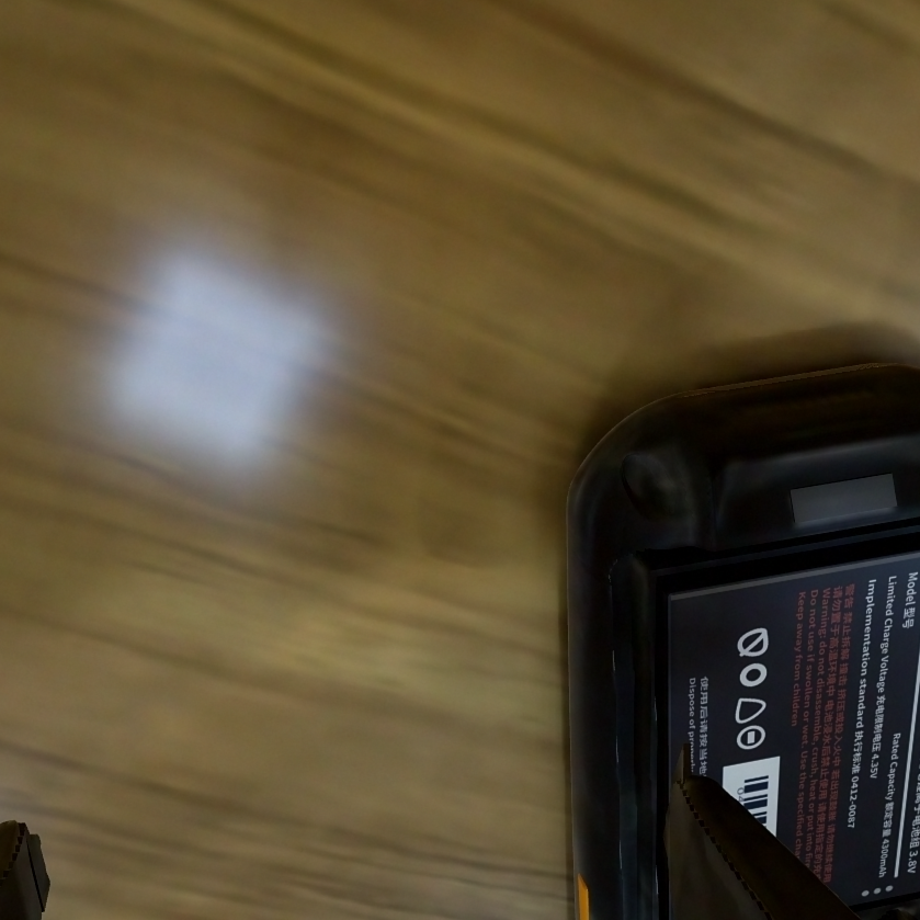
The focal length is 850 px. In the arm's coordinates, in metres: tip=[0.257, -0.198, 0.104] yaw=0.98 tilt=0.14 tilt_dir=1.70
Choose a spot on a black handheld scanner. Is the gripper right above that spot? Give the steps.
Black handheld scanner: pixel (765, 488)
Spot straight below the gripper: (325, 579)
Error right in the picture ≈ 0.061 m
Error up in the picture ≈ 0.024 m
Picture right, in the arm's axes = (cos(yaw), sin(yaw)) = (cos(0.98), sin(0.98)) = (0.557, 0.830)
Picture up, in the arm's axes = (-sin(yaw), cos(yaw)) = (-0.830, 0.557)
Move = error right × picture right + error up × picture up = 0.061 × (0.557, 0.830) + 0.024 × (-0.830, 0.557) = (0.014, 0.064) m
Target = tip + move = (0.257, -0.198) + (0.014, 0.064) = (0.271, -0.134) m
Length of the move = √(0.014² + 0.064²) = 0.066 m
Lined up (within 0.02 m)? 0.066 ≥ 0.02, so no
